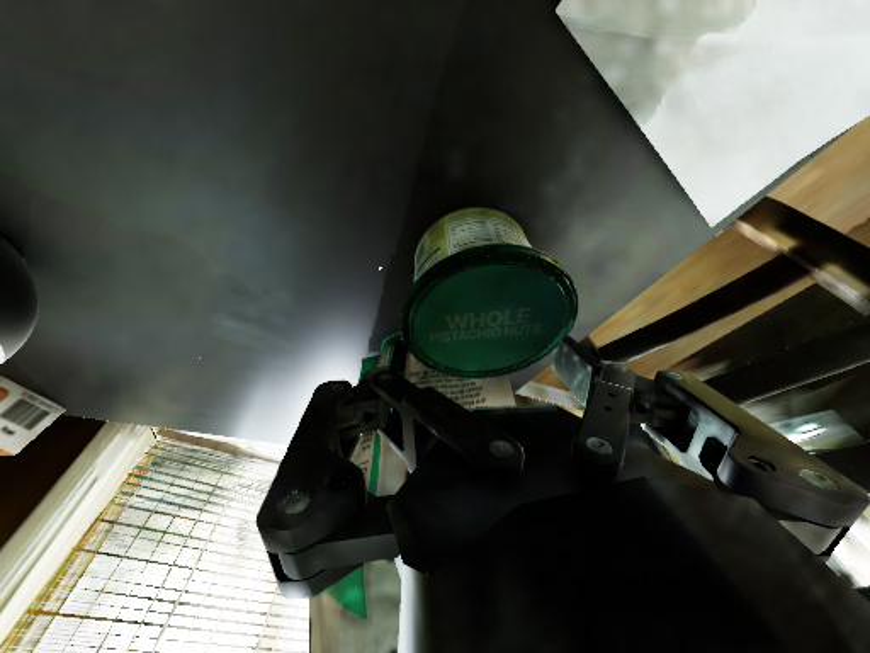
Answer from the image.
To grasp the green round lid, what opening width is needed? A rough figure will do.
Close to 9 centimetres.
